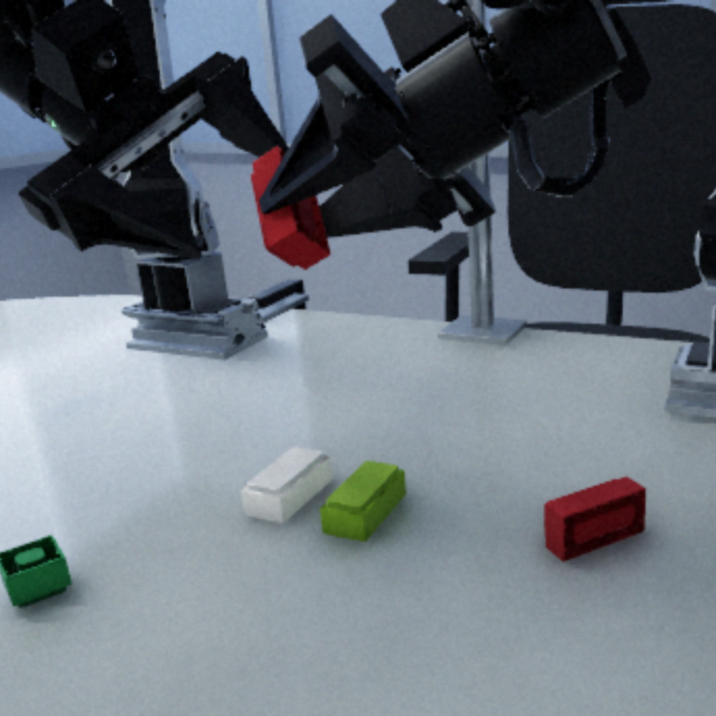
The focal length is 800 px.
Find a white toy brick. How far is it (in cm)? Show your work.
Pixel: (293, 474)
Edges: (250, 516), (321, 452)
Size in the image = sqrt((321 - 250)^2 + (516 - 452)^2) = 96 px
Real size: about 6.6 cm
Distance from the camera = focal length * real size / size in the image = 800 * 6.6 / 96 = 55.0 cm
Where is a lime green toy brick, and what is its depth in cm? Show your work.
Pixel: (384, 488)
Edges: (333, 535), (393, 465)
Size in the image = sqrt((393 - 333)^2 + (535 - 465)^2) = 92 px
Real size: about 6.5 cm
Distance from the camera = focal length * real size / size in the image = 800 * 6.5 / 92 = 56.5 cm
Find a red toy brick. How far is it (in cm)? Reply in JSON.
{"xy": [301, 231], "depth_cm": 44.6}
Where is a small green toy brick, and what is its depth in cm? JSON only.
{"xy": [17, 567], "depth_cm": 46.2}
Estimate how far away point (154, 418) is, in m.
0.70
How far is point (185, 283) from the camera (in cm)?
83.4
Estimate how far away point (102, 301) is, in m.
1.06
